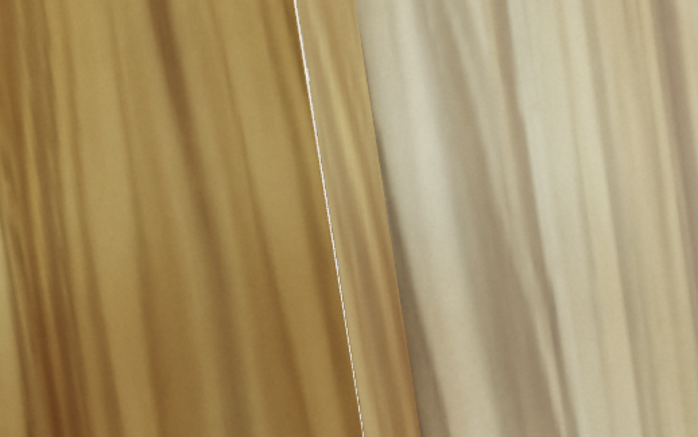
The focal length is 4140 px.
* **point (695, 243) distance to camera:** 7.6 ft.
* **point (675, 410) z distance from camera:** 7.7 ft.
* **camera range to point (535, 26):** 7.5 ft.
